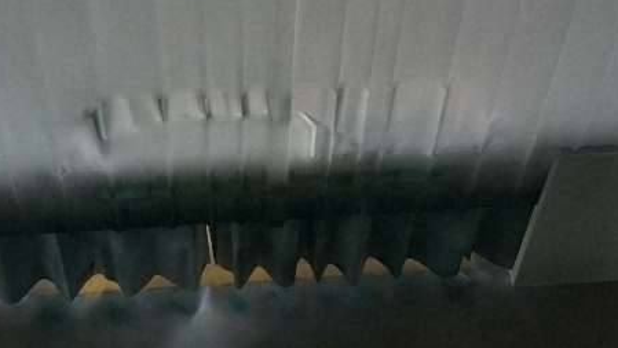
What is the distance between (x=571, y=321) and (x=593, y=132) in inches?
31.36

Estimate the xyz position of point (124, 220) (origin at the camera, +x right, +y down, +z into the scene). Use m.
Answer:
(-0.502, 0.127, 3.400)

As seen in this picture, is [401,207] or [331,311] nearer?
[401,207]

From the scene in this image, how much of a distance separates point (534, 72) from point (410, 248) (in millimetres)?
961

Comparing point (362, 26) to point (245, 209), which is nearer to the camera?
point (362, 26)

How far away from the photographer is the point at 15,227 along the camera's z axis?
11.089 ft

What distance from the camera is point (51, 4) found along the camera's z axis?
8.745 ft

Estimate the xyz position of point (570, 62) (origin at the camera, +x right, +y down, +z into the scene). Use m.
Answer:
(0.634, -0.270, 3.014)

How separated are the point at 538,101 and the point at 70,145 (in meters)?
1.17

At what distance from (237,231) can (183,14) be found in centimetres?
95.0

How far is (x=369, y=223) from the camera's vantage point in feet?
11.79

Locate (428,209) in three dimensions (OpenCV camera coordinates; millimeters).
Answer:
(338, 101, 3514)

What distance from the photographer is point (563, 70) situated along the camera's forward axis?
3038 mm

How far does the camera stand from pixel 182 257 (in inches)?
142.99

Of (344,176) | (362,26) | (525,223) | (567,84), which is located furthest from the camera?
(525,223)

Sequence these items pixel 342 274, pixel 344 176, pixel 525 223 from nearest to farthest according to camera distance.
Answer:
1. pixel 344 176
2. pixel 525 223
3. pixel 342 274

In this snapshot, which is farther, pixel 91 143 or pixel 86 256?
pixel 86 256

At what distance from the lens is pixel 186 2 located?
2700 mm

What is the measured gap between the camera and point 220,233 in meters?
3.65

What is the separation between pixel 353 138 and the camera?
318.8 cm

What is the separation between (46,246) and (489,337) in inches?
53.09

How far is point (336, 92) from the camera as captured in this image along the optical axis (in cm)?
299.9

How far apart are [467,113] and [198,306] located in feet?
3.72
